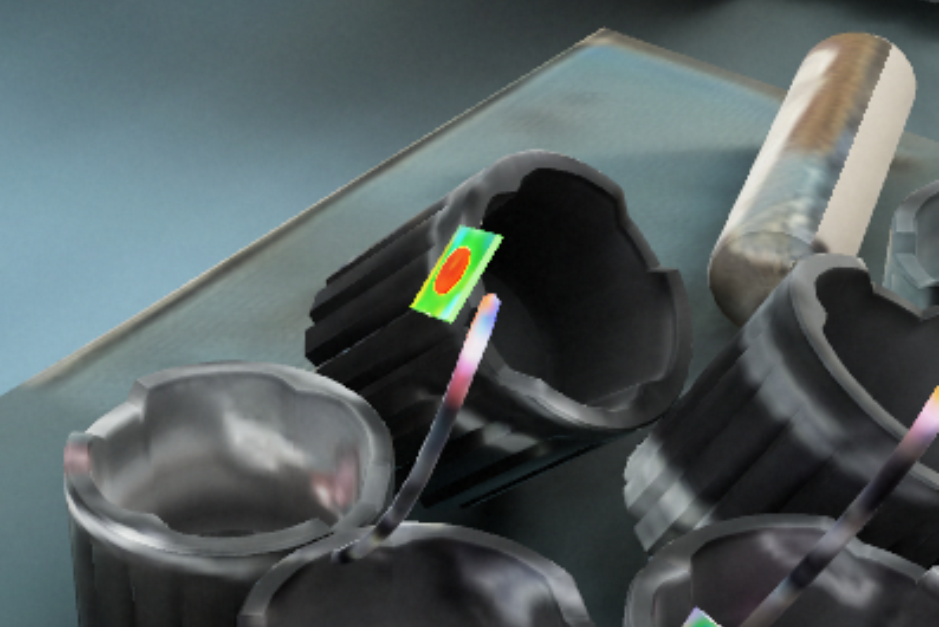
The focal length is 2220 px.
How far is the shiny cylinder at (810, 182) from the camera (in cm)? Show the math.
Actual size ≈ 3.1 cm
Endpoints: (756, 157), (872, 211)
Size in the image = √((872 − 756)² + (211 − 157)²) = 128 px
Depth = focal length × actual size / size in the image = 2220 × 3.1 / 128 = 53.8 cm
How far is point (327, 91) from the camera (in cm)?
223.0
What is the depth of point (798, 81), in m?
0.589
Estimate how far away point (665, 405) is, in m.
0.446
